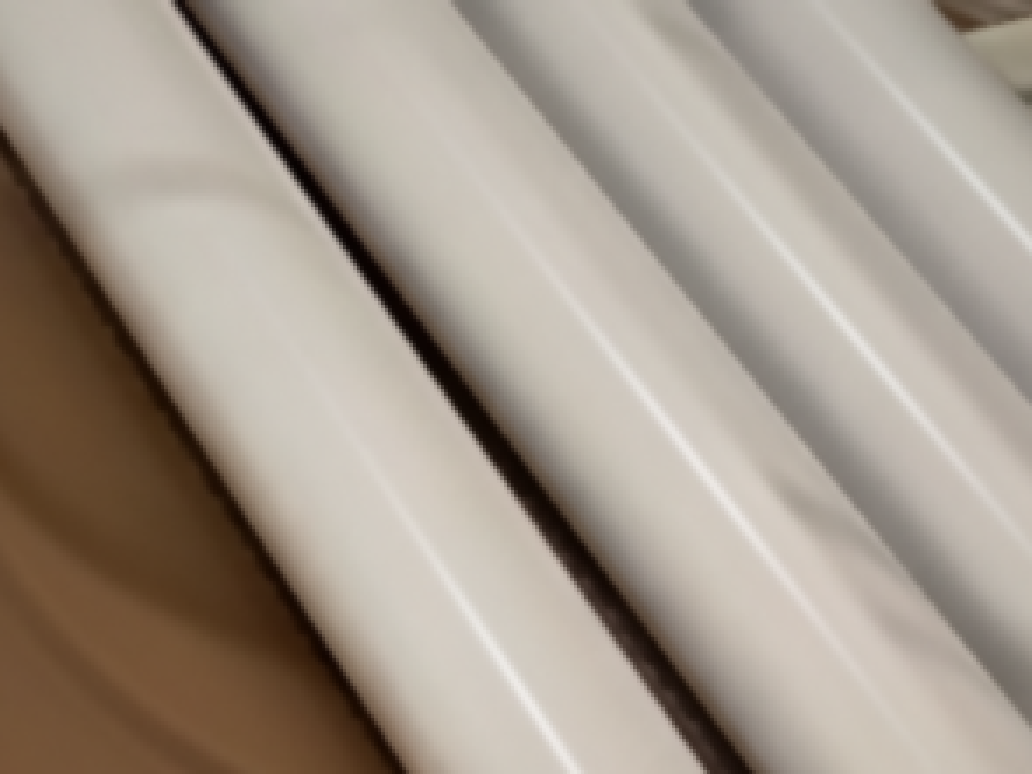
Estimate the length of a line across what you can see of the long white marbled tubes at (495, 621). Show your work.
Physical size ≈ 3.7 cm
Opposite edges: (367, 710), (566, 572)
Apparent size = sqrt((566 - 367)^2 + (710 - 572)^2) = 242 px
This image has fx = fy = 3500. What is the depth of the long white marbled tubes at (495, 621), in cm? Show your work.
Depth = focal length * physical size / apparent size = 3500 * 3.7 / 242 = 53.5 cm
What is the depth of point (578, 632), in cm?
52.4
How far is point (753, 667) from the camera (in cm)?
53.2
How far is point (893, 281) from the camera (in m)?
0.57
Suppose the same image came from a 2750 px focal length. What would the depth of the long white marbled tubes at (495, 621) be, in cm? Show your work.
Depth = focal length * physical size / apparent size = 2750 * 3.7 / 242 = 42.0 cm
